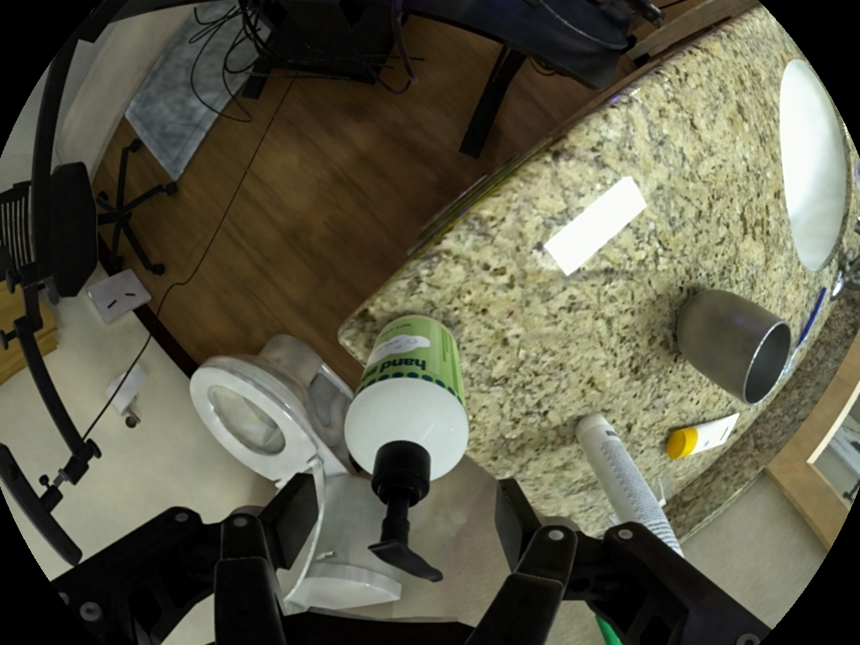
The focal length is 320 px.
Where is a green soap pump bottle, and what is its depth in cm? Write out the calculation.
Location: (427, 376)
Opposite edges: (356, 390), (465, 402)
Apparent span = √((465 − 356)² + (402 − 390)²) = 110 px
Physical span ≈ 5.8 cm
Depth = focal length × physical span ÷ apparent span = 320 × 5.8 ÷ 110 = 16.9 cm
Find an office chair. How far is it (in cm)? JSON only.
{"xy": [76, 266], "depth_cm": 58.4}
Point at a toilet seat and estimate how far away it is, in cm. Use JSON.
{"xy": [277, 469], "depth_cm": 86.9}
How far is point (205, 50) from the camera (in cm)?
71.5
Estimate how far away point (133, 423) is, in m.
0.773
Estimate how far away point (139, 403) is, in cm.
84.8
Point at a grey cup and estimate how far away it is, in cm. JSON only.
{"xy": [733, 330], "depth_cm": 17.4}
